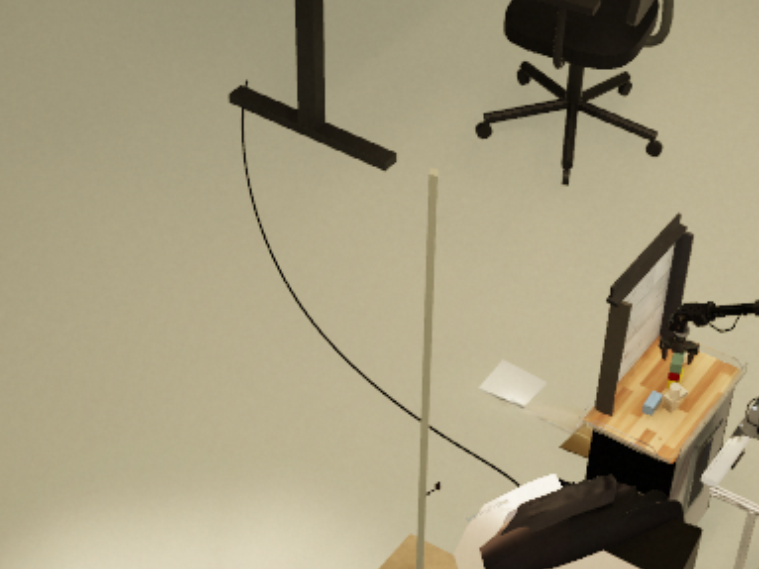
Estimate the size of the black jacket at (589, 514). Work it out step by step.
Real size ≈ 46.5 cm
Opposite edges: (481, 555), (657, 490)
Size in pixels = √((657 − 481)² + (555 − 490)²) = 188 px
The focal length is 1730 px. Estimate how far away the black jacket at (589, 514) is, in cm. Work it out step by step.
Distance = focal length × real size ÷ size in pixels = 1730 × 46.5 ÷ 188 = 427.9 cm
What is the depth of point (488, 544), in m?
4.021
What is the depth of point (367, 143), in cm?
582.2
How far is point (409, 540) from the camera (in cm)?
464.9
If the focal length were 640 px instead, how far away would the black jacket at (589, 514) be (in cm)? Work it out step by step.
Distance = focal length × real size ÷ size in pixels = 640 × 46.5 ÷ 188 = 158.3 cm
